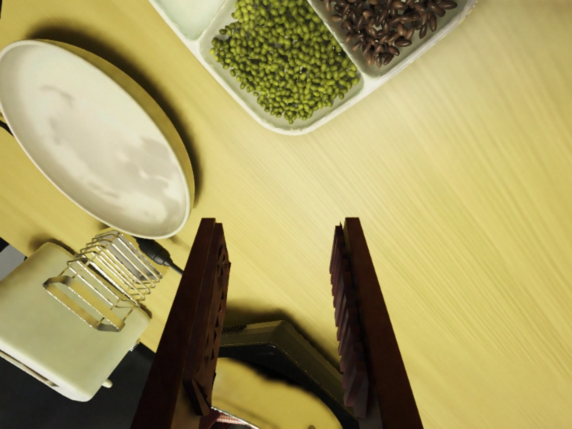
Input: What distance separates the black power cord at <145, 244> from the camera, in centimeters? Just the number.
Output: 40.3
Input: Estimate the camera's range to the white plate at <109, 172>. (Unit: centimeters) Just the number.
Output: 38.4
Input: How far into the scene is the surface at <423, 298>, counting from the camera, in centimeters? Just the number.
Output: 32.7
Input: Along the viewing direction, how far away is the surface at <2, 424>, in centimeters? Just the number.
Output: 84.3
